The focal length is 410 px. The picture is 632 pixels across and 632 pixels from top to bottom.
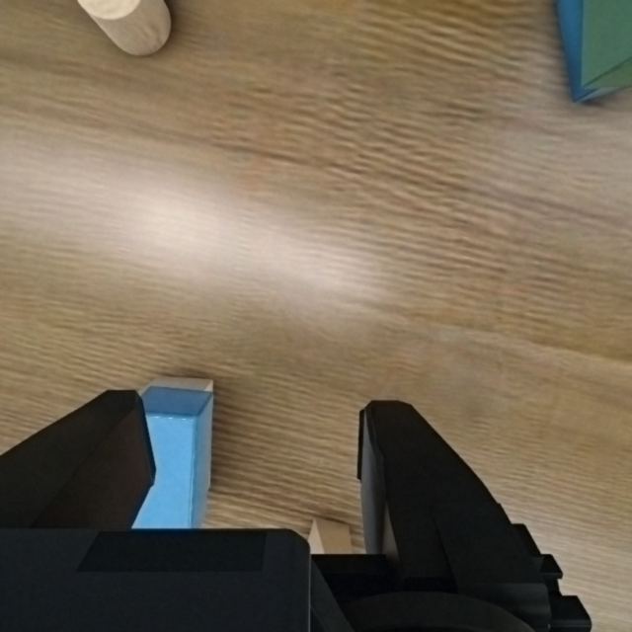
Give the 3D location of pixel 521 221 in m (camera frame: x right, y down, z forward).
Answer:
(0.105, -0.048, 0.208)

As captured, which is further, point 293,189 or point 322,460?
point 322,460

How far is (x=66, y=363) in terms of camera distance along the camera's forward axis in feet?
0.712

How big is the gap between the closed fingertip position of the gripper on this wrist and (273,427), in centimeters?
12.9

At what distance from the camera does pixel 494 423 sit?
0.735 ft

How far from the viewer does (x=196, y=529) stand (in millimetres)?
28

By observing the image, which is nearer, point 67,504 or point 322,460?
point 67,504

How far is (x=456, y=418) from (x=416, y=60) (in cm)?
18.4

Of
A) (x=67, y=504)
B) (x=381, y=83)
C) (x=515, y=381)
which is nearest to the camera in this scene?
(x=67, y=504)

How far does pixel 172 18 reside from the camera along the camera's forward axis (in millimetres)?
192

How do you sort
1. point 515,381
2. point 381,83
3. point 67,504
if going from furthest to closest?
point 515,381 → point 381,83 → point 67,504

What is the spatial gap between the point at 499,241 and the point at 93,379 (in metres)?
0.226

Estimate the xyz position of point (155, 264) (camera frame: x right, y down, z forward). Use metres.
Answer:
(-0.083, -0.027, 0.209)

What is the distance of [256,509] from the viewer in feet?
0.757

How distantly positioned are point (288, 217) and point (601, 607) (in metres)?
0.292

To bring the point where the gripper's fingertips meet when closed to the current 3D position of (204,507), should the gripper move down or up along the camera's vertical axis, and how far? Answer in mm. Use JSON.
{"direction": "down", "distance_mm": 62}

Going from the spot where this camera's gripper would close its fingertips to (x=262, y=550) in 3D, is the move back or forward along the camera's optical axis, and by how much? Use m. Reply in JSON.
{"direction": "back", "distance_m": 0.072}

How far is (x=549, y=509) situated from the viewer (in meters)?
0.232

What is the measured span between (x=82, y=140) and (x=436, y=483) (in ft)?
0.728

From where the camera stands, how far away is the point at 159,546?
0.027 meters

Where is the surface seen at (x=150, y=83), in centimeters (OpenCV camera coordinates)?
(-8.0, -11.2, 19.6)

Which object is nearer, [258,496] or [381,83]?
[381,83]

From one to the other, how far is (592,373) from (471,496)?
0.665 feet

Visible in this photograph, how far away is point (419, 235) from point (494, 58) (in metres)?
0.090

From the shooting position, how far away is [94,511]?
0.235ft

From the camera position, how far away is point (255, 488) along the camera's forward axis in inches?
9.01

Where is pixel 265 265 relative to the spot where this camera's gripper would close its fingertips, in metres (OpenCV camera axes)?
(-0.012, -0.055, 0.111)
